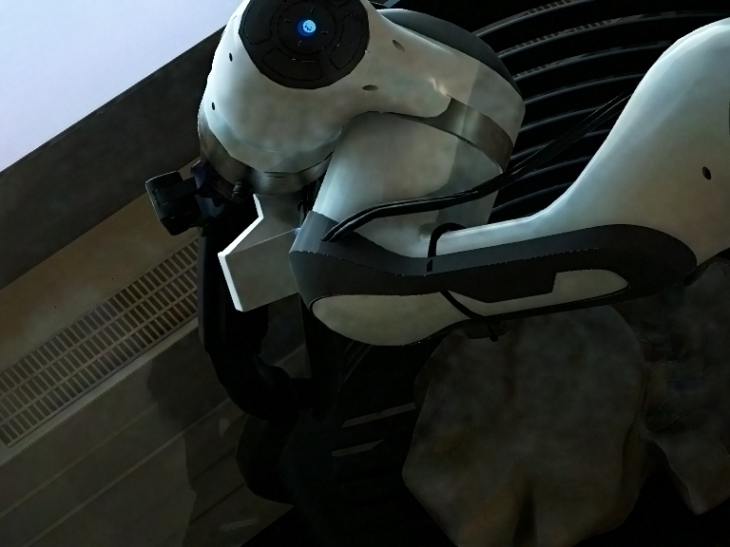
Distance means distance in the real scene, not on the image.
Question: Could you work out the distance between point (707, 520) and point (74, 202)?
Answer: About 83 centimeters

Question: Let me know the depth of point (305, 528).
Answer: About 255 centimeters

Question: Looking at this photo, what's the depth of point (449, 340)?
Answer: About 217 centimeters

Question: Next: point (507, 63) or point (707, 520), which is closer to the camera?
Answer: Point (507, 63)

